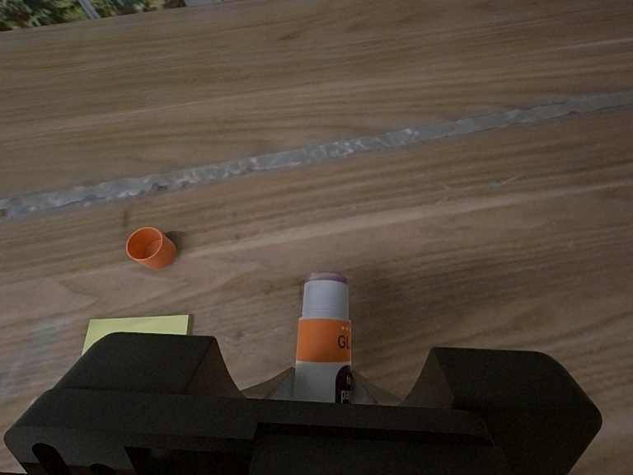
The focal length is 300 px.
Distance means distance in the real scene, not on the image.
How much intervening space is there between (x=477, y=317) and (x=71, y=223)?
13.78 inches

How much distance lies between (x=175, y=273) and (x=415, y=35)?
371 millimetres

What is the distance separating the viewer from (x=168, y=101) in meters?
0.325

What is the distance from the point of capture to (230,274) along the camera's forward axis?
0.248m

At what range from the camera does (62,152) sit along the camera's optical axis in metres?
0.301

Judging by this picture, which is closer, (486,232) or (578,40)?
(486,232)

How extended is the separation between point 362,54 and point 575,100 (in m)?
0.227

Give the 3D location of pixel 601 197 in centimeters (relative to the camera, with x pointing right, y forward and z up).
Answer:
(25.0, 26.7, 3.5)

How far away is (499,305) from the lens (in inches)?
9.16

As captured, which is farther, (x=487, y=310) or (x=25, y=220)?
(x=25, y=220)

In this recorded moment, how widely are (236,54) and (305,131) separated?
141 mm

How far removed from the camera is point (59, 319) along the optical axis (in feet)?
0.777

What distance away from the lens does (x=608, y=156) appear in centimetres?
28.4

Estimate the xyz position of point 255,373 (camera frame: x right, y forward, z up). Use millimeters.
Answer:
(-43, 218, -98)

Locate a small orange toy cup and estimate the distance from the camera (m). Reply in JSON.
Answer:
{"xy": [163, 250], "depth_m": 0.236}

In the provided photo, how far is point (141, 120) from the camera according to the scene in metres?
0.315

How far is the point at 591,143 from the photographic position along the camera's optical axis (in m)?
0.290

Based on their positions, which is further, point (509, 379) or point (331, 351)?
point (331, 351)
